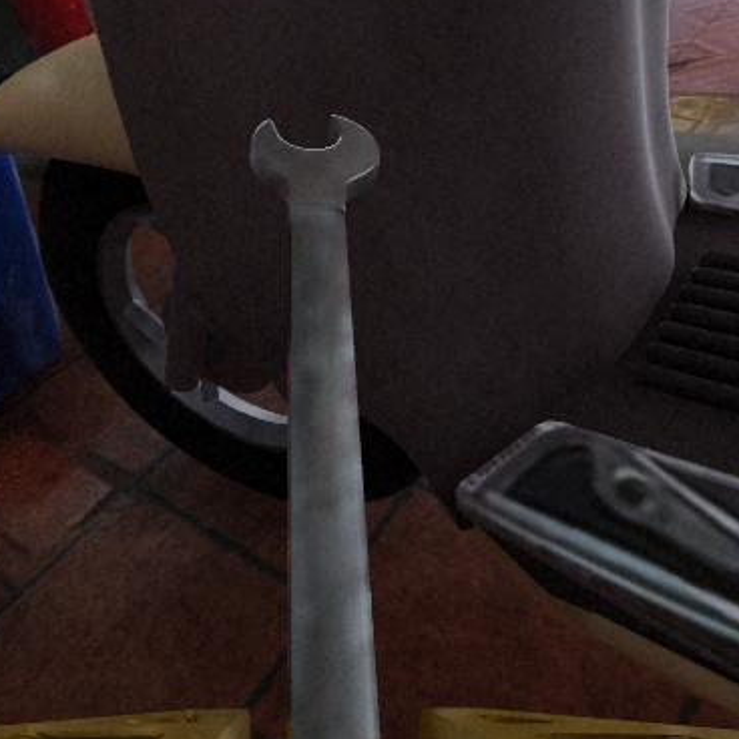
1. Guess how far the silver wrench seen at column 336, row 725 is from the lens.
around 69 millimeters
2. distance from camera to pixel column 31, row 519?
around 835 millimeters
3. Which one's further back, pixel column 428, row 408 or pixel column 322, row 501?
pixel column 428, row 408
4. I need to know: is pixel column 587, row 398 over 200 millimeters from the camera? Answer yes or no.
yes
